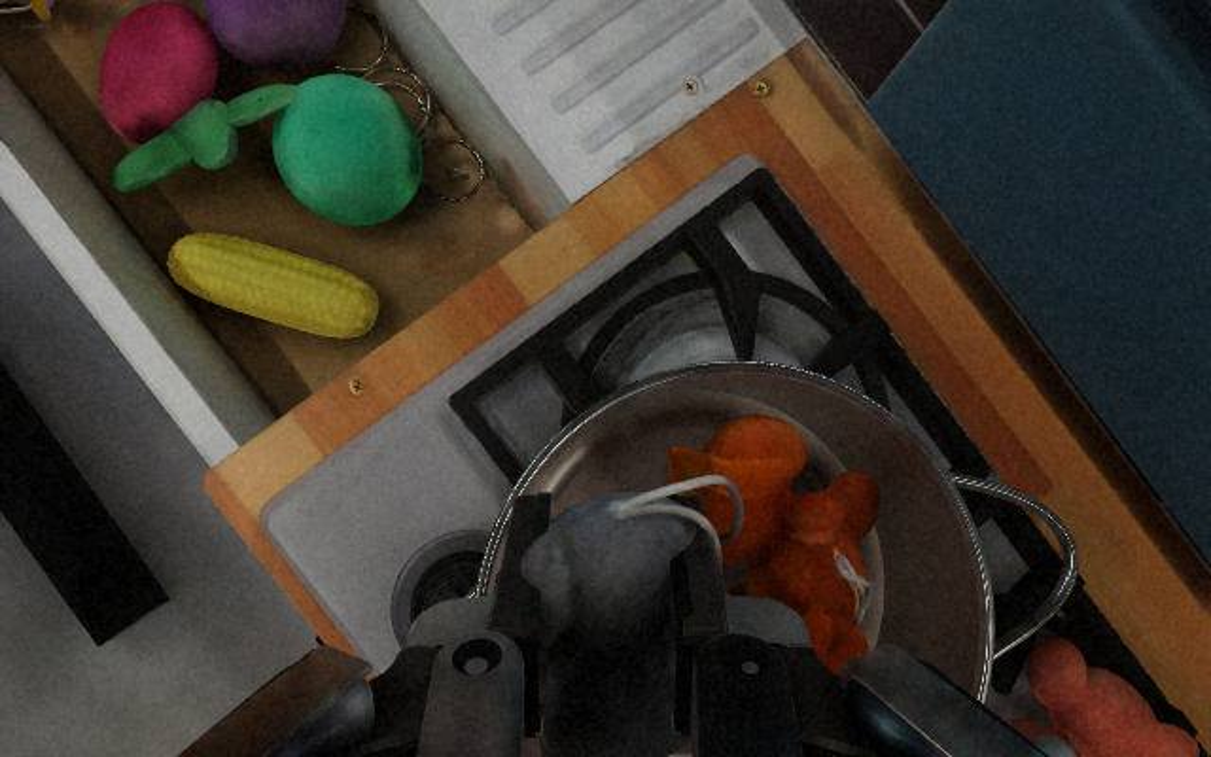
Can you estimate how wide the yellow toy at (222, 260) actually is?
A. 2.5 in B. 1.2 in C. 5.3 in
B
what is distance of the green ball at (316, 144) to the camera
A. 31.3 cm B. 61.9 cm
A
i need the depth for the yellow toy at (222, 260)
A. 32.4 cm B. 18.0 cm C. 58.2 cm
A
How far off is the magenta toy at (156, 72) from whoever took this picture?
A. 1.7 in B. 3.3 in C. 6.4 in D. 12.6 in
D
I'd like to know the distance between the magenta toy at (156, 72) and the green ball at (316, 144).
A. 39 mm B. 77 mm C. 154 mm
B
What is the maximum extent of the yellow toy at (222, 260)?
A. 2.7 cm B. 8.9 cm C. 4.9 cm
B
